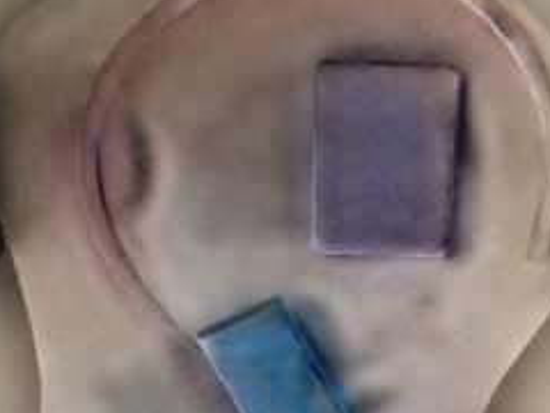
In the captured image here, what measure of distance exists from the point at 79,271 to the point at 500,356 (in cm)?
4.8

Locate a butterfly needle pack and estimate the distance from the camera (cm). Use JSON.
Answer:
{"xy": [241, 299], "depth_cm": 12.3}

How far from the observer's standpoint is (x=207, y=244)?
4.77 inches

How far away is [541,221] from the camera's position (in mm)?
120

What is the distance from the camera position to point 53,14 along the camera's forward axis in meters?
0.12

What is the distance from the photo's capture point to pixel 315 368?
0.12 m

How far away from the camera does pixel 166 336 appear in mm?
125

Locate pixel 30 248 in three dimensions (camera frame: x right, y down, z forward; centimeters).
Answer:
(-2.7, 0.5, 12.4)

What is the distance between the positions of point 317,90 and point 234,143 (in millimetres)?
10

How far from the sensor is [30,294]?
0.413 ft

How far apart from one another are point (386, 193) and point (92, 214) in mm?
31

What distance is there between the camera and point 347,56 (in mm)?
116

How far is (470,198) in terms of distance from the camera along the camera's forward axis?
4.70 inches

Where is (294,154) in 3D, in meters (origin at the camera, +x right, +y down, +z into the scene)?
(0.002, -0.005, 0.119)
